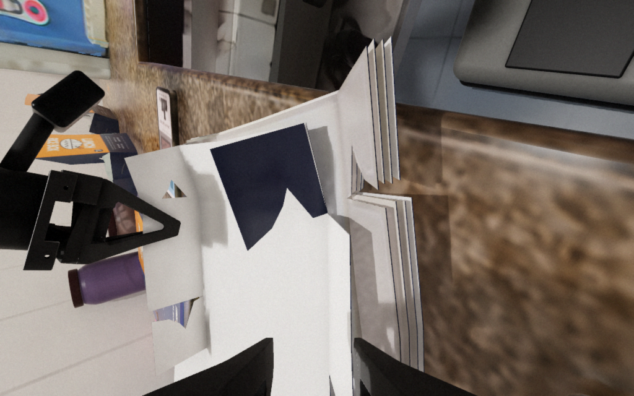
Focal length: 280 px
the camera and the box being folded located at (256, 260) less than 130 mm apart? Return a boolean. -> false
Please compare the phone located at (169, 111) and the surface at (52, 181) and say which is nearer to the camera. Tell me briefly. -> Closer: the surface at (52, 181)
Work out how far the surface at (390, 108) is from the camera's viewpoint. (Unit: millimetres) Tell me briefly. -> Looks like 107 mm.
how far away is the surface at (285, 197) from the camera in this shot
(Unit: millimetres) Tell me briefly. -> 194 mm from the camera.
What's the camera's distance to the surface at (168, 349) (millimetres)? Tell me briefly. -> Around 273 mm.
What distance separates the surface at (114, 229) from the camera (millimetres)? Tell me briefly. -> About 694 mm.
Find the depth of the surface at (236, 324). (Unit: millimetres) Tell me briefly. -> The depth is 261 mm.
